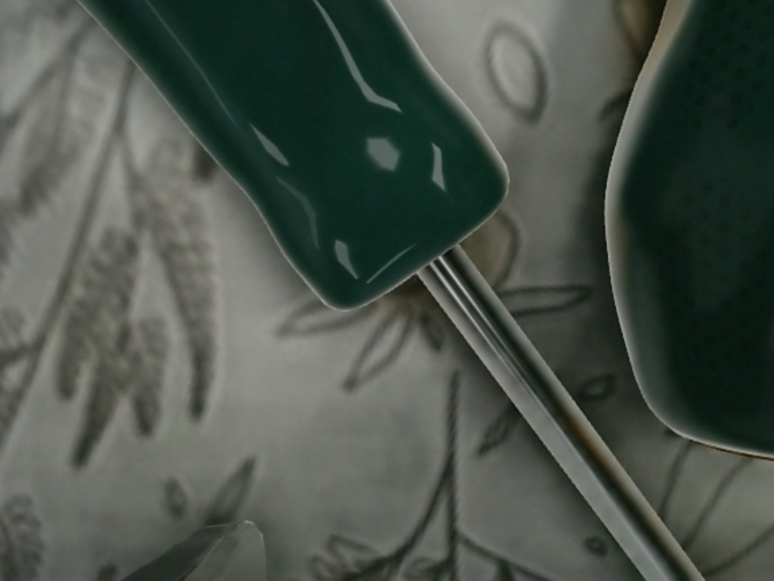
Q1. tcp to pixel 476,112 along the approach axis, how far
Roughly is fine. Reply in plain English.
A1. Roughly 3 cm.

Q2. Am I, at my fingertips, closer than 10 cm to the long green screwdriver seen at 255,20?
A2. yes

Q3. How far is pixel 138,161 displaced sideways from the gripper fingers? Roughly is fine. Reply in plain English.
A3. That's 4 cm left.

